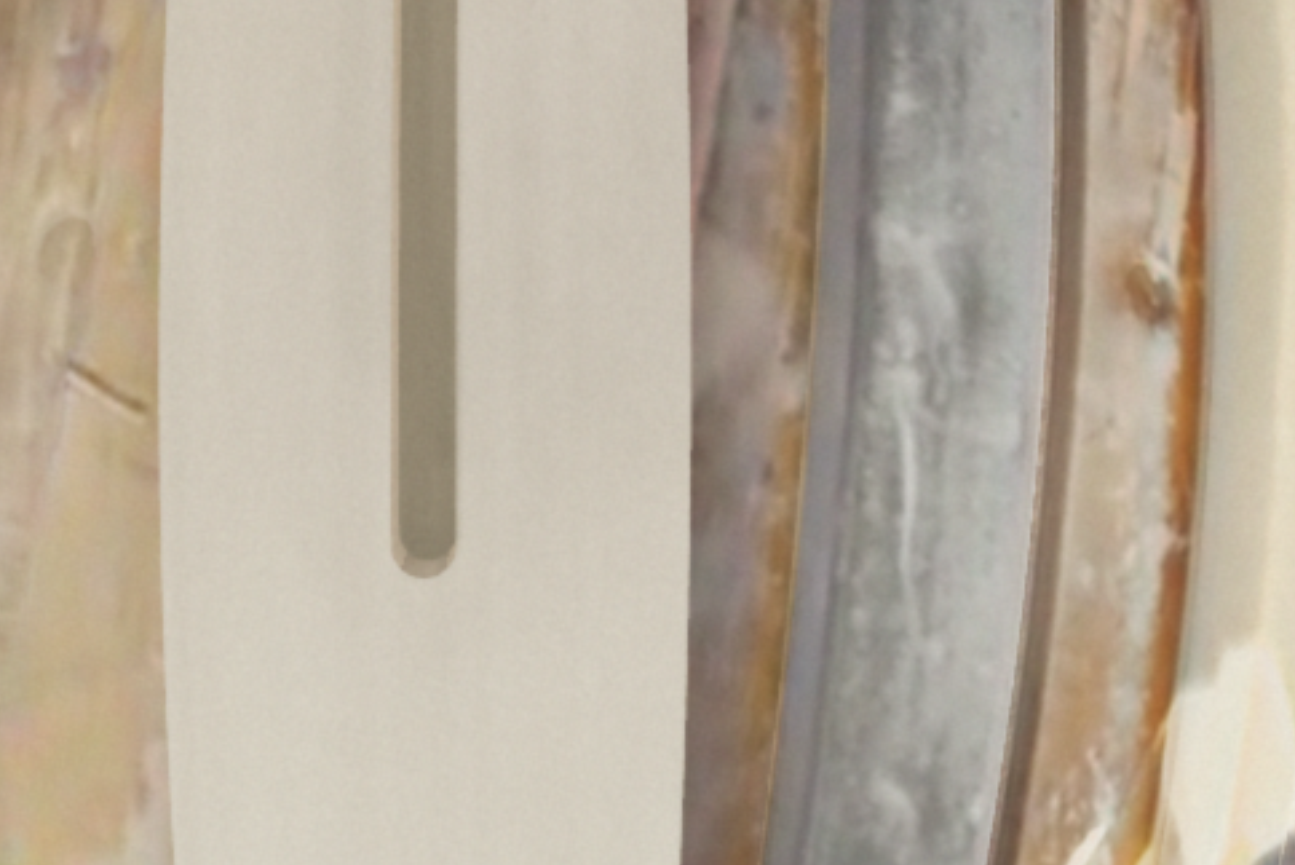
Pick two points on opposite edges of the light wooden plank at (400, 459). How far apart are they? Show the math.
Physical span ≈ 8.2 cm
Edges: (161, 459), (690, 459)
Span in the image = 690 - 161 = 529 px
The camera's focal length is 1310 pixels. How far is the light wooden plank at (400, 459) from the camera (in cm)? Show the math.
Distance from the camera = focal length × physical span / span in the image = 1310 × 8.2 / 529 = 20.3 cm
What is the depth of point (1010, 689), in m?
0.25
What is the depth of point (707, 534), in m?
0.25
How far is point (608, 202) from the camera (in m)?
0.20
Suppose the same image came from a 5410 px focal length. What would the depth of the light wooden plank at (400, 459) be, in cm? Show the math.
Distance from the camera = focal length × physical span / span in the image = 5410 × 8.2 / 529 = 83.9 cm
